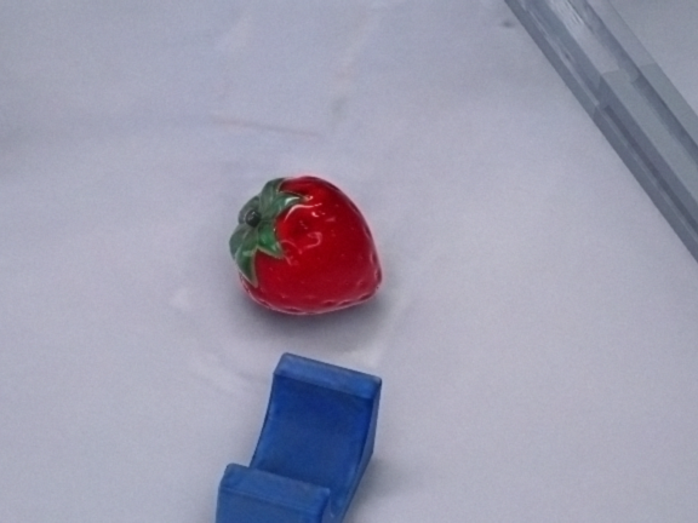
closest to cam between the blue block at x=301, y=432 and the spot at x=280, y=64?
The blue block at x=301, y=432.
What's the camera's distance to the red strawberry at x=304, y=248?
105.9 cm.
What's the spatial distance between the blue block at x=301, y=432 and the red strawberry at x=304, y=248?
6.3 cm.
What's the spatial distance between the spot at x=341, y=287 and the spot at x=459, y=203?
7.9 cm.
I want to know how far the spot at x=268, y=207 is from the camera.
106.9 cm.
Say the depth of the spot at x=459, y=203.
113.4 cm.
